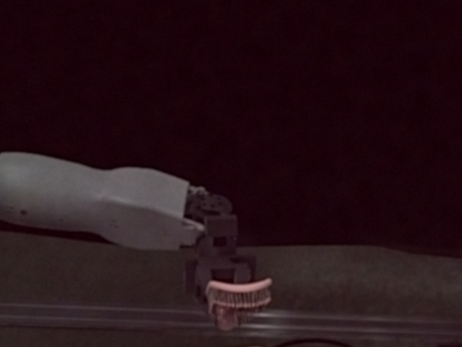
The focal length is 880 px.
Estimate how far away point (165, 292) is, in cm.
233.9
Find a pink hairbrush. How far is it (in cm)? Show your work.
Location: (242, 295)
Edges: (209, 306), (266, 303)
Size in pixels = sqrt((266 - 209)^2 + (306 - 303)^2) = 57 px
True size ≈ 7.2 cm
Distance = focal length * true size / size in pixels = 880 * 7.2 / 57 = 111.2 cm
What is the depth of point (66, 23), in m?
1.979
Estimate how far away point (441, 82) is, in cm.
214.6
